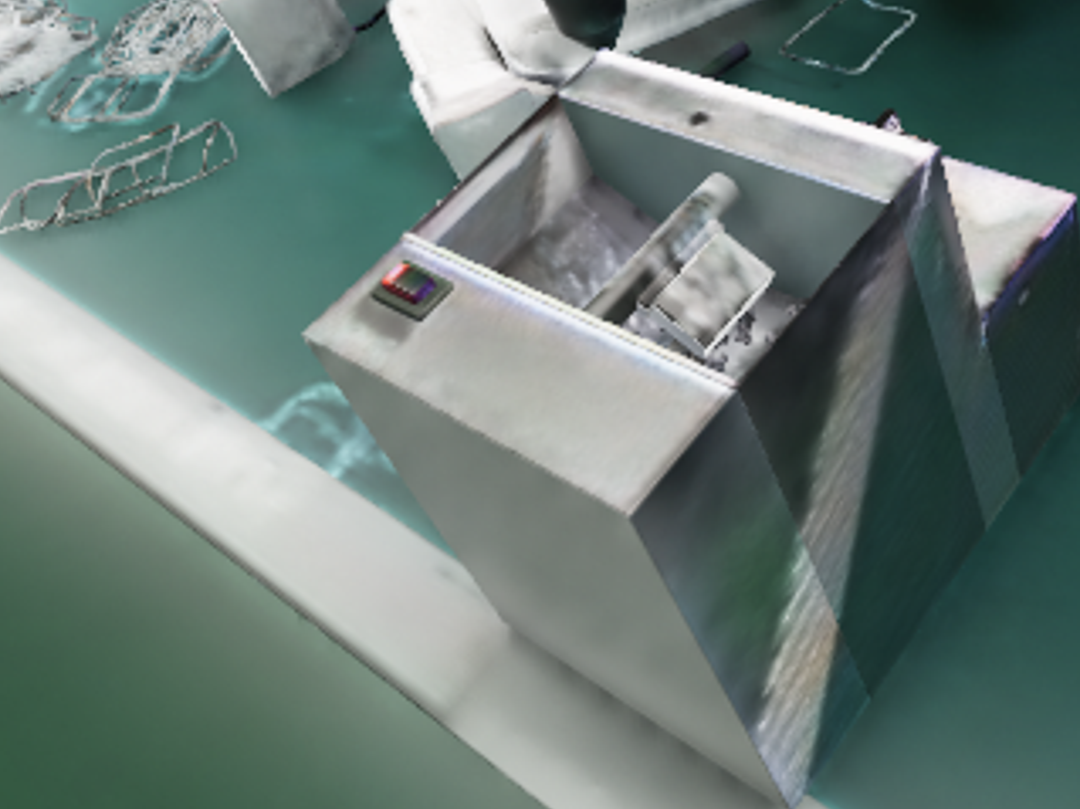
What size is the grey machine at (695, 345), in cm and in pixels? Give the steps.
Actual size ≈ 20.0 cm
Edge pixels: (457, 183), (981, 540)
Size in the image = √((981 - 457)² + (540 - 183)²) = 634 px
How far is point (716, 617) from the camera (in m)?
0.375
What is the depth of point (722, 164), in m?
0.429
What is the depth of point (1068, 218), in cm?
47.0
